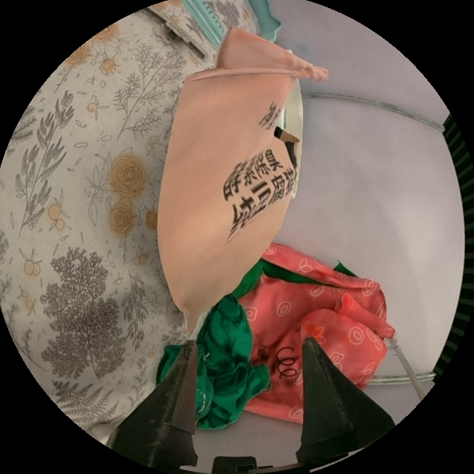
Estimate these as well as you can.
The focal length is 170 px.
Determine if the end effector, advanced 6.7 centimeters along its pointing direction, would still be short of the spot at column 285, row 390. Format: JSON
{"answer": true}
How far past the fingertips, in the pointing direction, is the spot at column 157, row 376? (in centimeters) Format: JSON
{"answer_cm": 5.4}
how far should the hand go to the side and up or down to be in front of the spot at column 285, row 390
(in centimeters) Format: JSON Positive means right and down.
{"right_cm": 11.8, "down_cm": 37.3}
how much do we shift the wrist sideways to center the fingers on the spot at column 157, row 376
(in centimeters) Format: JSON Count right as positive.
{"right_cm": -13.8}
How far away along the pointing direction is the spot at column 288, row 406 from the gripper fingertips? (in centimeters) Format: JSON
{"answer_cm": 6.1}
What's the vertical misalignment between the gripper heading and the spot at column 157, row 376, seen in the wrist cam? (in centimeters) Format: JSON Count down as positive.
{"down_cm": 17.0}
